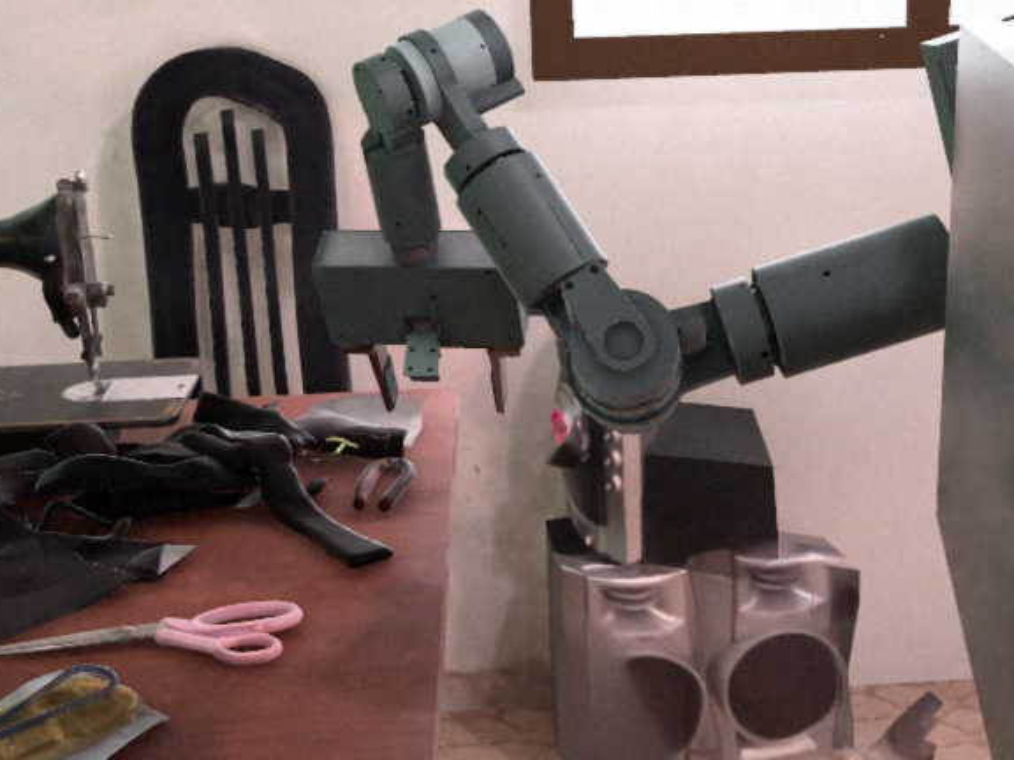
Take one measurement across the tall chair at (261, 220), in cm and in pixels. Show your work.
Physical size ≈ 27.2 cm
Opposite edges: (142, 229), (337, 215)
Apparent size = √((337 − 142)² + (229 − 215)²) = 196 px
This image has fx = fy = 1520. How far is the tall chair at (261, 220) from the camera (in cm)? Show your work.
Depth = focal length × physical size ÷ apparent size = 1520 × 27.2 ÷ 196 = 210.9 cm
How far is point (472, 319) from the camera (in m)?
1.183
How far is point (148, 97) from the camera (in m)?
2.103
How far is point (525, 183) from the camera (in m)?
1.023
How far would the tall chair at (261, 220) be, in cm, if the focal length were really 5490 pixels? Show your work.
Depth = focal length × physical size ÷ apparent size = 5490 × 27.2 ÷ 196 = 761.9 cm
